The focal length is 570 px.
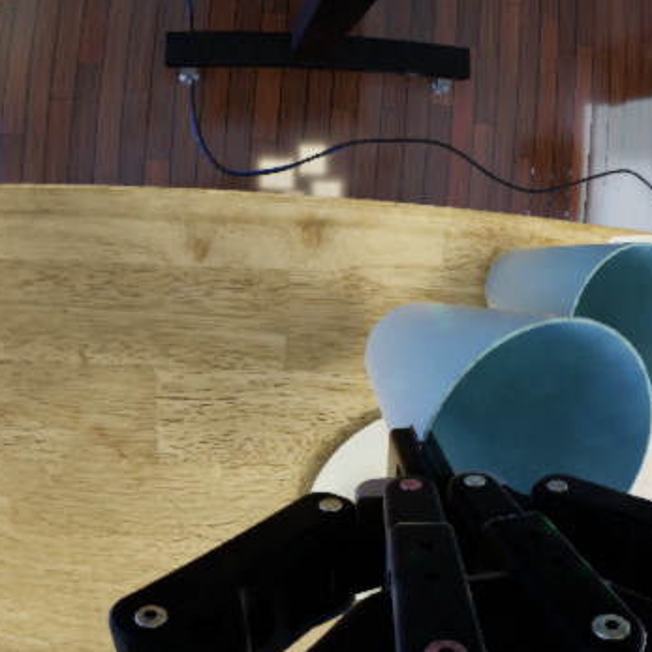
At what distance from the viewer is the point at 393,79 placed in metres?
1.193

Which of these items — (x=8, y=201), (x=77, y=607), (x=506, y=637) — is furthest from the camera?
(x=77, y=607)

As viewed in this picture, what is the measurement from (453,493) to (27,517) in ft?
1.148

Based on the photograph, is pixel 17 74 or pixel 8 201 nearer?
pixel 8 201

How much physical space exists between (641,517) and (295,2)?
126.9cm

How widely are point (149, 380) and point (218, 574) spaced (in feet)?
0.885

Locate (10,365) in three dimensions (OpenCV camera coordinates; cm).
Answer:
(-20.3, 2.7, 32.6)

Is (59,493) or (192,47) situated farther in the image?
(192,47)

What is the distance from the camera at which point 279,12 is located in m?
1.114

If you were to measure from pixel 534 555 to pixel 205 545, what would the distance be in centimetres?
33.8

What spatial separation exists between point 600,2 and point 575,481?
157.5 centimetres

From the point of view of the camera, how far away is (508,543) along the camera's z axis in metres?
0.092

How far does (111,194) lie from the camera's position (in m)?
0.314

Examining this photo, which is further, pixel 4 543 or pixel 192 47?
pixel 192 47

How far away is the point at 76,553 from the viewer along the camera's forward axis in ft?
1.199

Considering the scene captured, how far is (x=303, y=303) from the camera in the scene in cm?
35.0

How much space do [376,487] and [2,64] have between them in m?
1.312

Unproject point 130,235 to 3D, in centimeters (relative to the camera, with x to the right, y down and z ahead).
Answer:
(-11.7, -5.3, 32.2)

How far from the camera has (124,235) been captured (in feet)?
1.054

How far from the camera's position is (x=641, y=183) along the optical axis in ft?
4.479

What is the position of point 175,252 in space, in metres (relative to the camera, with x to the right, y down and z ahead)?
(-0.090, -0.043, 0.329)

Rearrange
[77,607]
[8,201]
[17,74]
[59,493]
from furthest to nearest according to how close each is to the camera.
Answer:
[17,74]
[77,607]
[59,493]
[8,201]

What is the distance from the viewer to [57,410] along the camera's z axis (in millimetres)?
339
